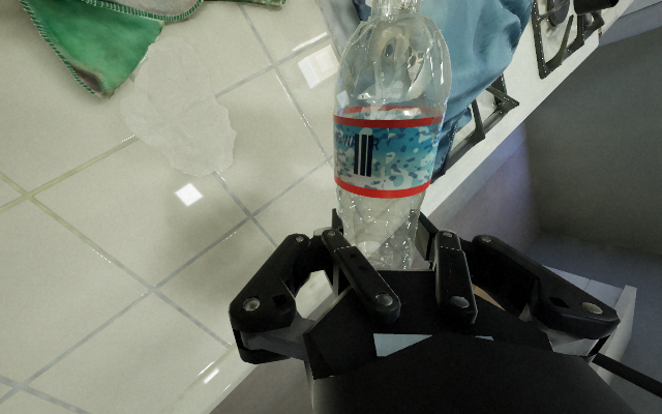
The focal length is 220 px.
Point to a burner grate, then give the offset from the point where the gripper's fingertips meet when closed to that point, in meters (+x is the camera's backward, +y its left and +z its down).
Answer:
(480, 127), offset (-0.184, -0.214, -0.142)

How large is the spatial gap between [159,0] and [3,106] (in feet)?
0.428

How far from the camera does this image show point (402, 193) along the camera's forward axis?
118mm

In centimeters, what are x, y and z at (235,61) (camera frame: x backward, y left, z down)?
(-20.6, 9.1, -13.8)

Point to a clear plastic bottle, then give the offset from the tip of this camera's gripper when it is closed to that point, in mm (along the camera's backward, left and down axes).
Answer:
(375, 136), offset (71, 13, -44)

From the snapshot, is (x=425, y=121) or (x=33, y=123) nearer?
(x=425, y=121)

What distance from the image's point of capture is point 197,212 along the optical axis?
0.211m

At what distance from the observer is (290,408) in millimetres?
1423

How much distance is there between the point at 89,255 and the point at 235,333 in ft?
0.626

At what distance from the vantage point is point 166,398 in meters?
0.224

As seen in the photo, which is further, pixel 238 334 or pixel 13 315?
pixel 13 315

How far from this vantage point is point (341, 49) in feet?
0.855

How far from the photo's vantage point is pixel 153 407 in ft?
0.721

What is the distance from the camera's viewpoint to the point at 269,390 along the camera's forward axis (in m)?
1.330

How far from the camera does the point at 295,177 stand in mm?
251

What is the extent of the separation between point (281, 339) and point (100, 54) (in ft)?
0.775

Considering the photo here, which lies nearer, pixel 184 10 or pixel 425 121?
pixel 425 121

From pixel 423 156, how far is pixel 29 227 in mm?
280

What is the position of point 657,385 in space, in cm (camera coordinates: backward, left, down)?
(-53.1, -79.9, 43.7)
